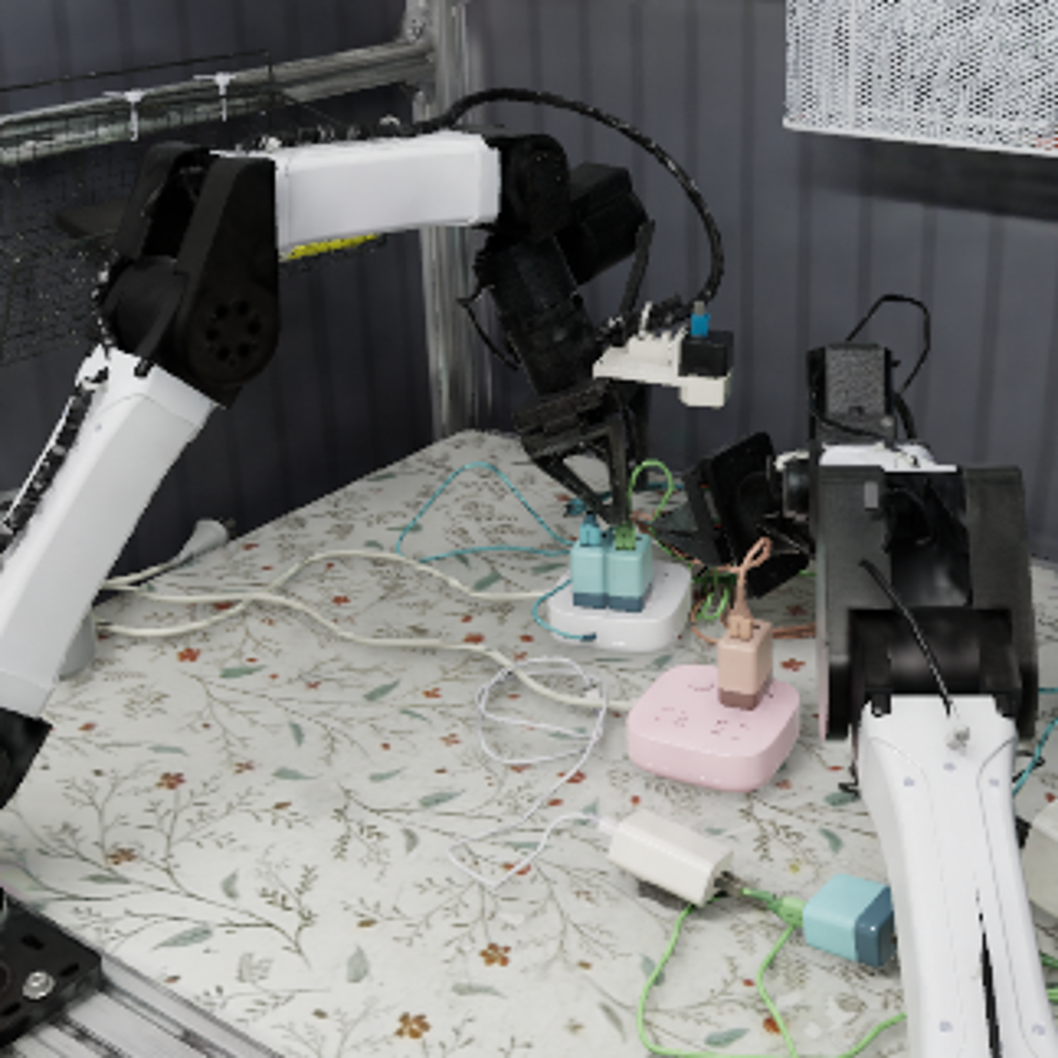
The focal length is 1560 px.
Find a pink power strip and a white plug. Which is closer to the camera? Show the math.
Pink power strip: at (755, 745), depth ≈ 96.3 cm
White plug: at (682, 866), depth ≈ 84.7 cm
Depths: 84.7 < 96.3
Answer: white plug
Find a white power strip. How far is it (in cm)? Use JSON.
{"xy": [676, 578], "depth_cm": 117.8}
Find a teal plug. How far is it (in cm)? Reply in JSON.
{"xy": [627, 594], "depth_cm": 112.0}
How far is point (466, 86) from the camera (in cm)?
148.5
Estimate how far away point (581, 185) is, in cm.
108.0
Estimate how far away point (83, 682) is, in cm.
111.9
